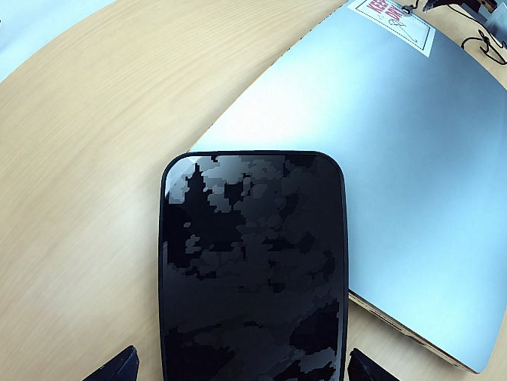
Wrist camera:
Input: How far forward must the end effector still travel before its fingertips draw level with point x=383, y=105 in inches?
Output: 3 in
Input: Should the TCP slide left or right to align with point x=383, y=105?
Output: Right
Input: Teleop check: in the wrist view, should I jog up or down to line up with the black rounded slab at x=256, y=285, and how far in inches?
Output: Up 1 in
